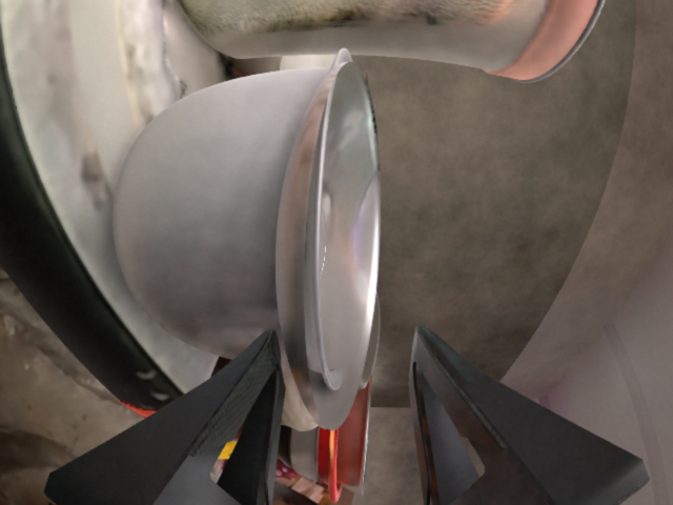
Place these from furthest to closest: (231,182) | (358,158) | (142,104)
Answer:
(358,158) > (142,104) > (231,182)

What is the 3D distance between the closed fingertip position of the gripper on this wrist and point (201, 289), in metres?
0.073

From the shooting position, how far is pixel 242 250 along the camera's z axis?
0.115 meters

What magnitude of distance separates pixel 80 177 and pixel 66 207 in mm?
20

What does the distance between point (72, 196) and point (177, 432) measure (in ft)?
0.500

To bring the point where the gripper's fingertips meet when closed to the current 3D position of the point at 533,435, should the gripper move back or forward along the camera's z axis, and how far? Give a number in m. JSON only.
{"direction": "back", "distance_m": 0.061}

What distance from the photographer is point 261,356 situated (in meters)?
0.075

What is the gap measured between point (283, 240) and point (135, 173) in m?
0.111

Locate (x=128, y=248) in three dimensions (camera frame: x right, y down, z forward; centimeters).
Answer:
(-11.4, -0.2, 13.3)

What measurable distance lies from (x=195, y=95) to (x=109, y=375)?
232 millimetres

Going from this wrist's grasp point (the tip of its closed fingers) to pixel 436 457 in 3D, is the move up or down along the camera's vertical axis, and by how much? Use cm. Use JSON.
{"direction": "down", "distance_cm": 2.8}

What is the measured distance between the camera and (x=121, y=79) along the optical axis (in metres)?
0.133

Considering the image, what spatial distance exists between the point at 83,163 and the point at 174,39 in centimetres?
13.8

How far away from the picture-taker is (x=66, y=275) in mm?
122

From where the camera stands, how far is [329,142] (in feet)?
0.604

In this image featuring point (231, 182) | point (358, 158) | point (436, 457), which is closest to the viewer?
point (436, 457)

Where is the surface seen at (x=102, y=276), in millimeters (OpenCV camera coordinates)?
(-143, 14, 139)

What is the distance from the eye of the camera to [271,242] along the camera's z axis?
0.113m

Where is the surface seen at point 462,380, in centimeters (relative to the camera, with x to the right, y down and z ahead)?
(2.9, 2.9, 5.8)

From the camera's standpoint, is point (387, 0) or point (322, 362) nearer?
point (322, 362)

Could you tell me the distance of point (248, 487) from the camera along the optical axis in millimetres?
63

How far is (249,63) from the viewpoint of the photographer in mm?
316

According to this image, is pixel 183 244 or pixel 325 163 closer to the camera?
pixel 183 244

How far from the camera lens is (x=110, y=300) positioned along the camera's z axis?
0.476 feet

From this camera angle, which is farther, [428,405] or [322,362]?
[322,362]

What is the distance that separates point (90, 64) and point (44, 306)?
0.166 meters

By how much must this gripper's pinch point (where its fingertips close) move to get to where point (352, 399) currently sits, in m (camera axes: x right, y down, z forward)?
(0.009, 0.072, 0.092)
